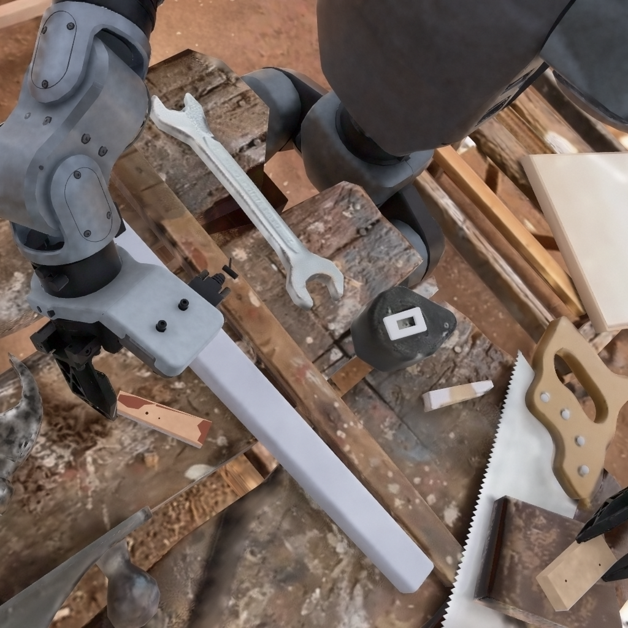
the hand plane seen at x=22, y=609 depth from viewpoint (centimeters)	40.7
the steel double ended wrench seen at x=245, y=195 depth (centimeters)	62.7
depth order the hand saw seen at x=543, y=471 vs the tan wooden block seen at x=576, y=563 - farther	hand saw
the surface at x=119, y=602 vs the white profile seen at x=362, y=525 nearer camera	surface at x=119, y=602
excess range of the surface at x=536, y=108 relative to the surface at x=118, y=216 (centimeters)	96.5
camera-to-surface at x=147, y=251 distance (centimeters)	55.5
distance camera to the surface at x=514, y=62 (centimeters)	46.3
